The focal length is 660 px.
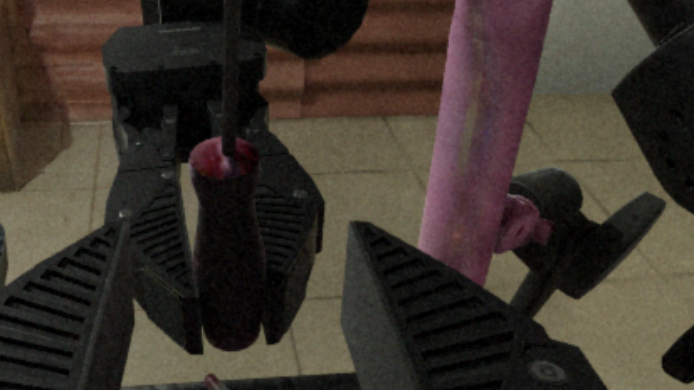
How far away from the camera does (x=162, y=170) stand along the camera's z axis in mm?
254

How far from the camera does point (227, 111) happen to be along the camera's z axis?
0.531ft

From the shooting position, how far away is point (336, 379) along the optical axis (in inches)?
29.80

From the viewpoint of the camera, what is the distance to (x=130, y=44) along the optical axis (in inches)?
12.22

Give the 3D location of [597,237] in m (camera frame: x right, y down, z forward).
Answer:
(0.088, 0.015, 0.269)

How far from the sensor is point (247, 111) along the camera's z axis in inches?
12.53

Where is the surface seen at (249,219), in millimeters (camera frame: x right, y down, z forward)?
(-30, 7, 187)

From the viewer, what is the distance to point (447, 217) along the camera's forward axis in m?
0.24

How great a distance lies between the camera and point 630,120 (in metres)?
0.49

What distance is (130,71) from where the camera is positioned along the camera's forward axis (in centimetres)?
28.8

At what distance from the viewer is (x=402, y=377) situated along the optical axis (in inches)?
4.34
